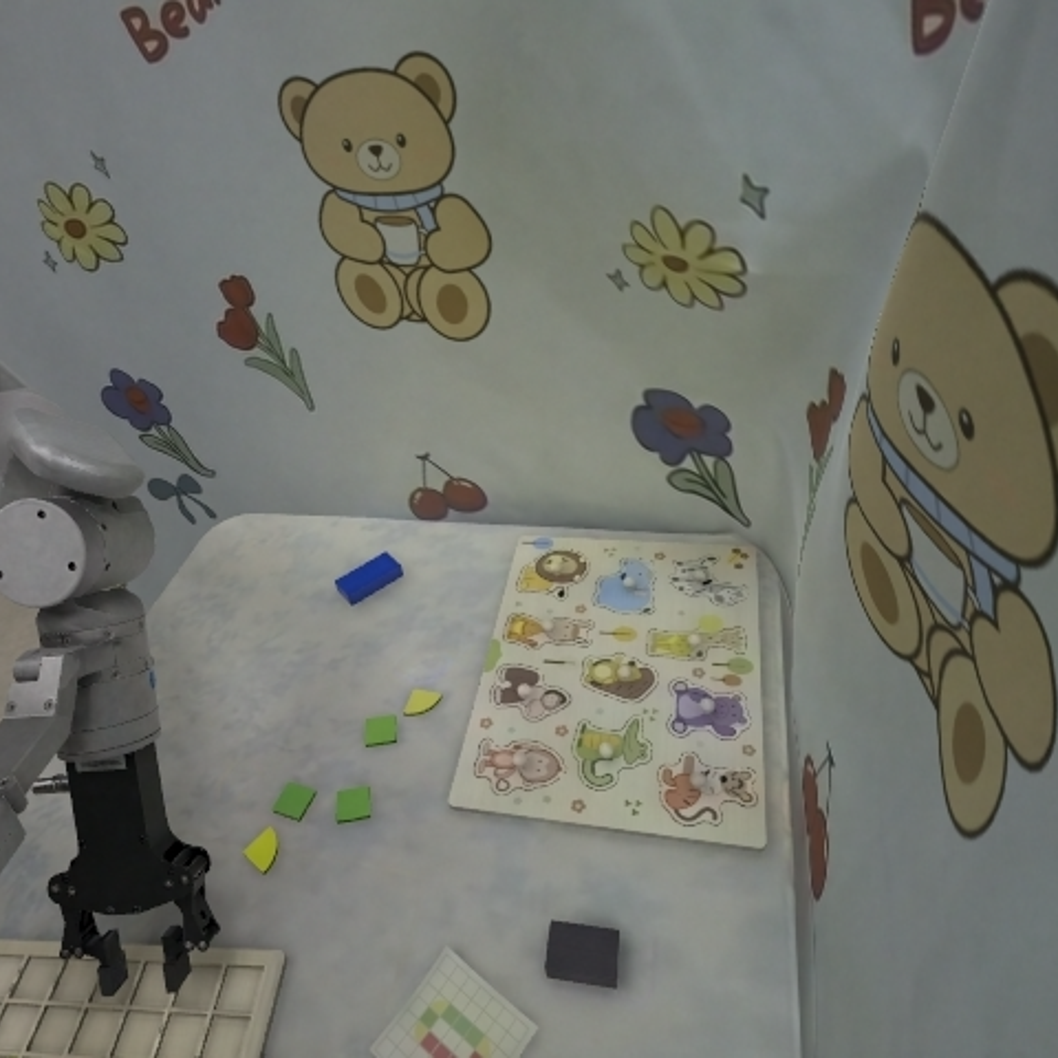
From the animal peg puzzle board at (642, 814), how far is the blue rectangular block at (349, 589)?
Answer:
Around 347 mm.
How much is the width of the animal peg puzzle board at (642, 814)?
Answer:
Around 225 mm.
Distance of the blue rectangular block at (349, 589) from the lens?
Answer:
Around 769 mm.
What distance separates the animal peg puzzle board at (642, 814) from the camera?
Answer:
Around 559 mm.
